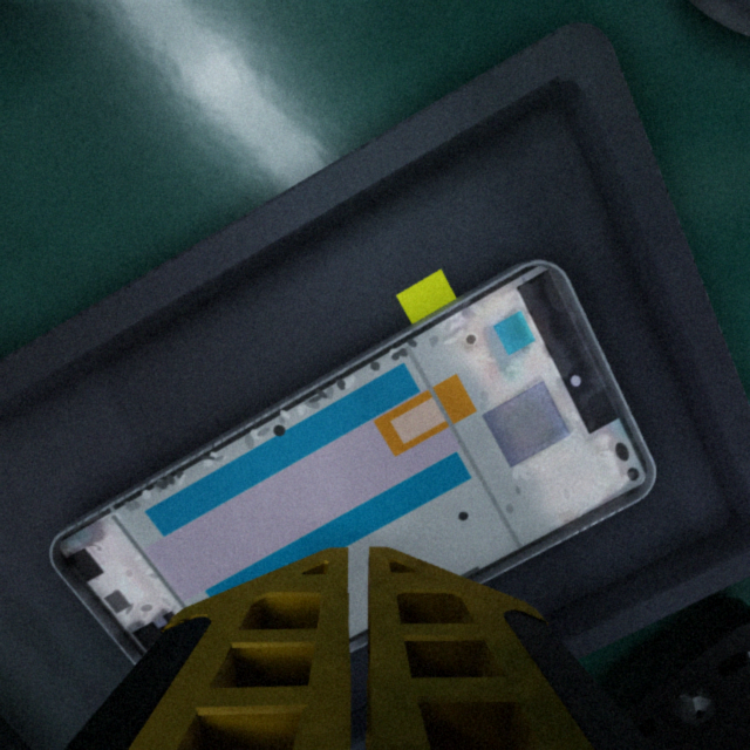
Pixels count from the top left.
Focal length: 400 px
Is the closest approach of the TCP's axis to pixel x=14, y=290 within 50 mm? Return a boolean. false
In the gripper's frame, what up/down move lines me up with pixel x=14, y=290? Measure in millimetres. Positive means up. +53
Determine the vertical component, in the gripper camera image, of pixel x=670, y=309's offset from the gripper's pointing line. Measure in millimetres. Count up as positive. +49
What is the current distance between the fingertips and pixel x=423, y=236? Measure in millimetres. 83
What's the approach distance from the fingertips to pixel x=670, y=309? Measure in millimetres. 33
